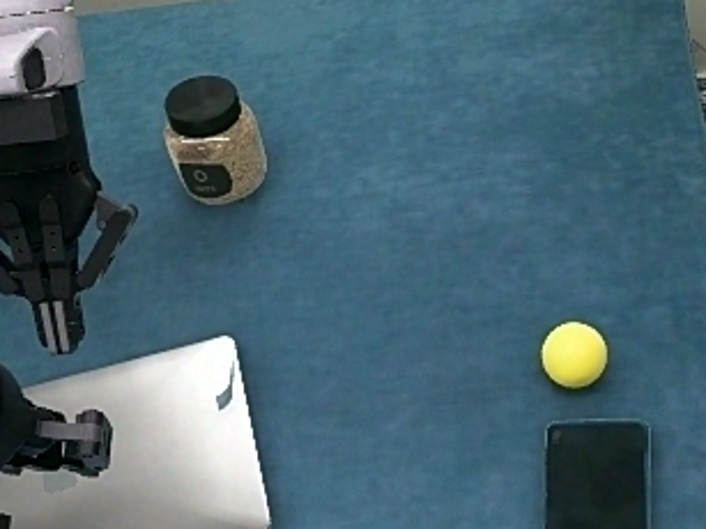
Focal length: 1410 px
Question: Depth-wise, which is further back, the clear jar at <226, 157> or the yellow ball at <569, 355>?
Answer: the clear jar

Question: Depth-wise, which is further back, the surface at <622, 300> or the surface at <516, 17>?
Answer: the surface at <516, 17>

Question: Depth-wise, which is further back, the black smartphone at <589, 504> or the surface at <288, 313>?
Answer: the surface at <288, 313>

Question: From this vantage point, how far off is the surface at <557, 320> (cm)?
Answer: 116.4 cm

Question: Let me know the depth of the surface at <210, 362>. [cm]
Answer: 117.5 cm

Question: Where along the depth axis is the surface at <658, 316>, counting from the camera (cm)?
Answer: 115.0 cm

